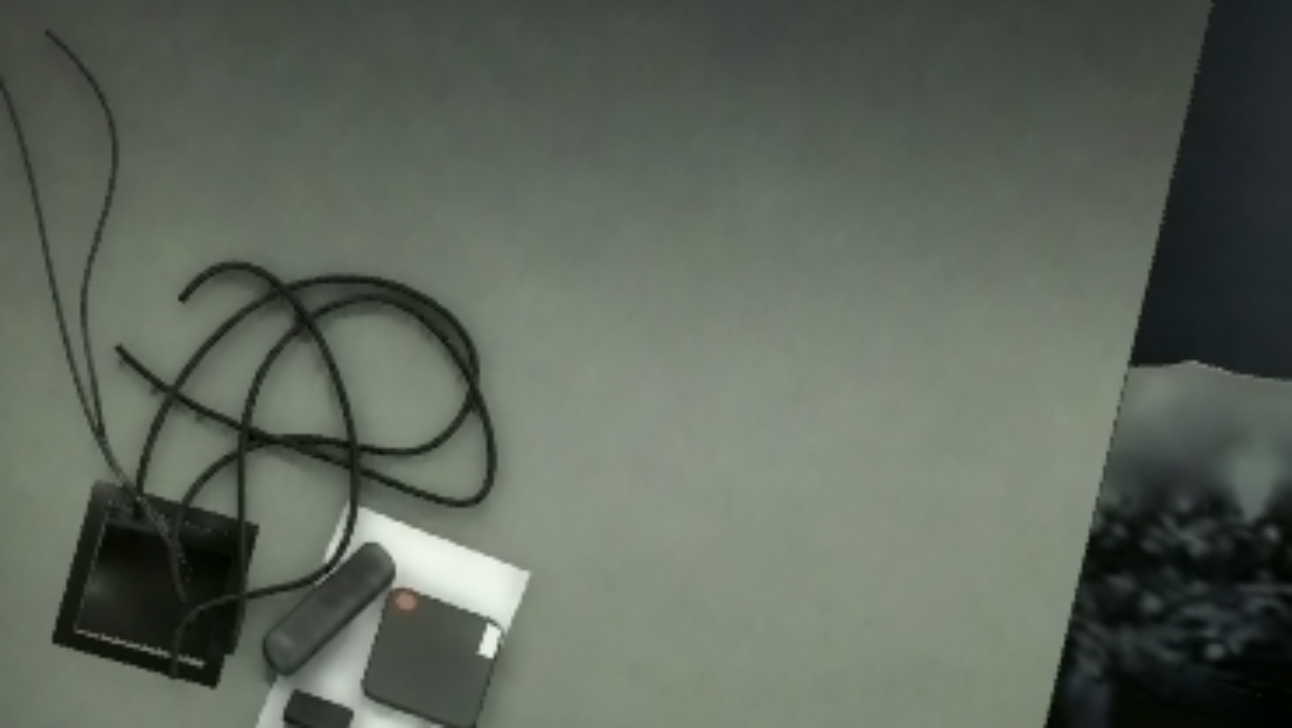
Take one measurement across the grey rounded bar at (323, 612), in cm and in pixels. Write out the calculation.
Physical size ≈ 11.5 cm
Edges: (268, 664), (388, 554)
Size in the image = √((388 − 268)² + (664 − 554)²) = 163 px
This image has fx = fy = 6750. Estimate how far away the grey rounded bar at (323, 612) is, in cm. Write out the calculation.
Distance from the camera = focal length × physical size ÷ size in the image = 6750 × 11.5 ÷ 163 = 476.2 cm
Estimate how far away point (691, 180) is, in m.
4.76
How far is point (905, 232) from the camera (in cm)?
476.6
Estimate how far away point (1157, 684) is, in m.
4.95
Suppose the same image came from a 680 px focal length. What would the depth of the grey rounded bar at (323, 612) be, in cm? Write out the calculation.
Distance from the camera = focal length × physical size ÷ size in the image = 680 × 11.5 ÷ 163 = 48.0 cm
